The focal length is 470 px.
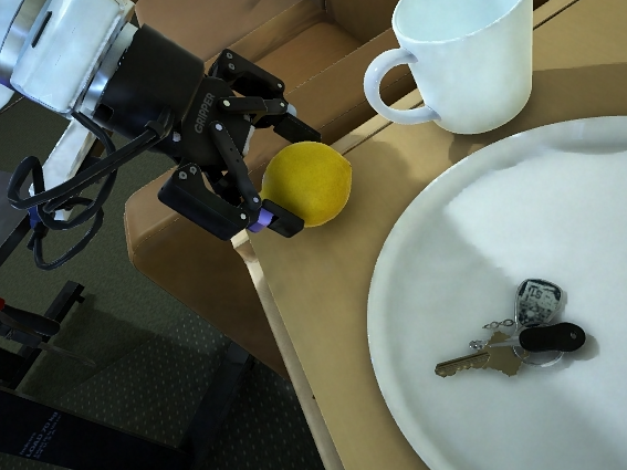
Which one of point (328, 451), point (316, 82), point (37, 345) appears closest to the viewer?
point (328, 451)

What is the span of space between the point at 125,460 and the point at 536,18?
3.164 ft

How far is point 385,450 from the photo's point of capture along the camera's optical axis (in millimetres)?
284

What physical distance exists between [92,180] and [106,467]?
80.9 centimetres

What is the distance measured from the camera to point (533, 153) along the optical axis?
344mm

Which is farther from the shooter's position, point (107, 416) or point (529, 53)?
point (107, 416)

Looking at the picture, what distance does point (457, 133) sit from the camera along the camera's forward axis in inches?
15.12

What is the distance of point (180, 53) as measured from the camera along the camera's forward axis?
1.023ft

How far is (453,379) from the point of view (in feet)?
0.929

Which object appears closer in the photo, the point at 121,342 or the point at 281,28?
the point at 281,28

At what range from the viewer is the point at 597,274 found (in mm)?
282

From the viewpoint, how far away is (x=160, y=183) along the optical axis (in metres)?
0.595

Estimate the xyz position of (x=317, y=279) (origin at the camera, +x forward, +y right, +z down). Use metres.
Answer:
(0.373, 0.003, 0.035)

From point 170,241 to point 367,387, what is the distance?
0.332 meters

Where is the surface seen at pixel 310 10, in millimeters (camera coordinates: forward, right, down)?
(1188, -8, -561)

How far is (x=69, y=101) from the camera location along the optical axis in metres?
0.246

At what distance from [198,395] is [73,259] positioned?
944 mm
